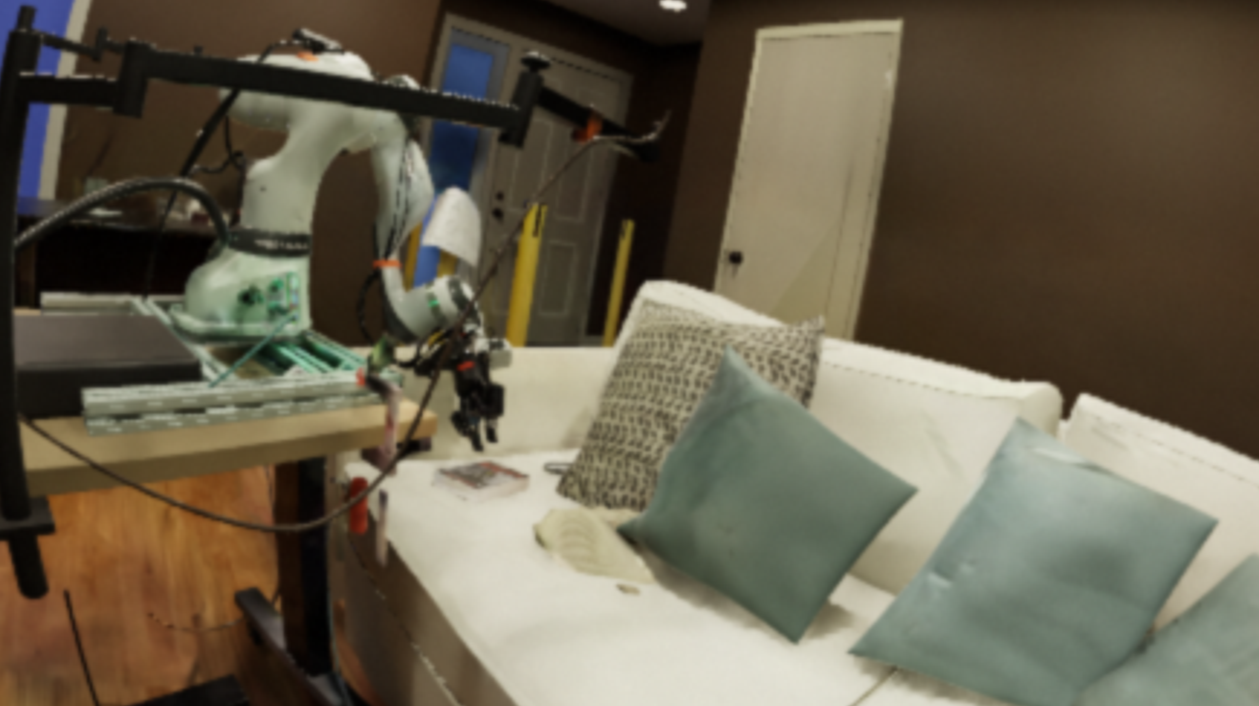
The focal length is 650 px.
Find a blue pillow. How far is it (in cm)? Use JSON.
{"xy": [771, 467], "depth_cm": 88.6}
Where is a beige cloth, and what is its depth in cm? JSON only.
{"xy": [574, 533], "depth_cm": 94.1}
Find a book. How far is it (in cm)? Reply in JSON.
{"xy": [470, 481], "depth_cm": 107.0}
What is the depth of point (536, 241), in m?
1.885
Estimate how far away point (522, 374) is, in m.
1.471
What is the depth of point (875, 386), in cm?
115.8
